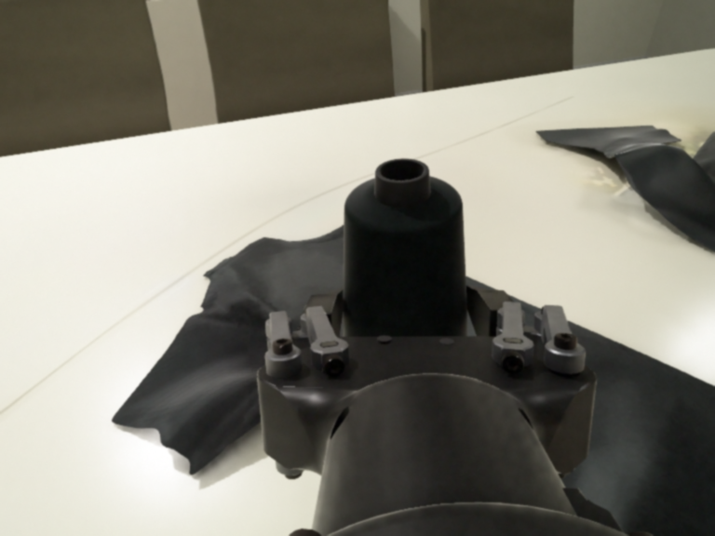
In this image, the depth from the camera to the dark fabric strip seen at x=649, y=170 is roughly 532 millimeters.
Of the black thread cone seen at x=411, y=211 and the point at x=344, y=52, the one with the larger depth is the point at x=344, y=52.
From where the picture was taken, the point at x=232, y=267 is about 480 millimeters away.
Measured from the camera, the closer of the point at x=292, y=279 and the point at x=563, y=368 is the point at x=563, y=368.
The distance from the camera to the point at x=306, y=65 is 1114 millimeters.
